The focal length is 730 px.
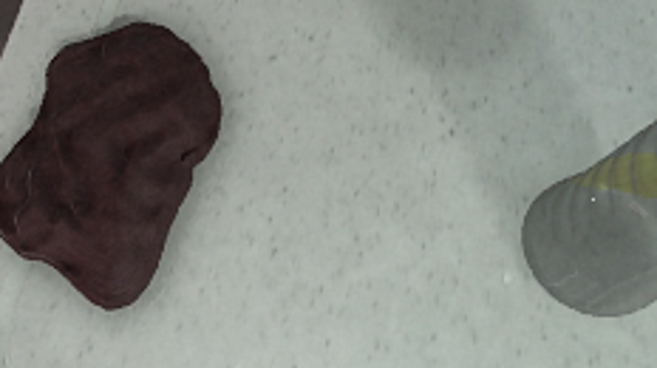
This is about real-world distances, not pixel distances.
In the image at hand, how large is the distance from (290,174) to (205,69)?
0.069 metres

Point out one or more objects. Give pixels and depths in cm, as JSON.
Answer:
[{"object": "brown cloth", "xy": [60, 208], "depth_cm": 32.8}]

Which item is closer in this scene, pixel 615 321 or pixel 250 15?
pixel 615 321

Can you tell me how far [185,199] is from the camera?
14.10 inches

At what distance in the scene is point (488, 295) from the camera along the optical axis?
14.19 inches

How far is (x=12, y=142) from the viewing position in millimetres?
350

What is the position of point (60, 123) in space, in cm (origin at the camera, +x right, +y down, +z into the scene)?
(-12.9, -2.9, 33.9)

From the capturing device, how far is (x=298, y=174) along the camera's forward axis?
36.9cm

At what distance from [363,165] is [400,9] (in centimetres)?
9.3

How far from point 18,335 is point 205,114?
0.138 metres

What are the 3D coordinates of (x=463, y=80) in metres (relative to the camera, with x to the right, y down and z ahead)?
(0.068, -0.054, 0.394)

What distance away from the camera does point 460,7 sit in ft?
1.337

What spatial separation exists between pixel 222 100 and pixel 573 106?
0.178 metres

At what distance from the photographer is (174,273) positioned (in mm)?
346

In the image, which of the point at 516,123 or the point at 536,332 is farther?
the point at 516,123

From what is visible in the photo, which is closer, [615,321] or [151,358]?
[151,358]

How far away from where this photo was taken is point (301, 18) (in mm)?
396

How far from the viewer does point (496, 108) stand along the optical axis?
391mm
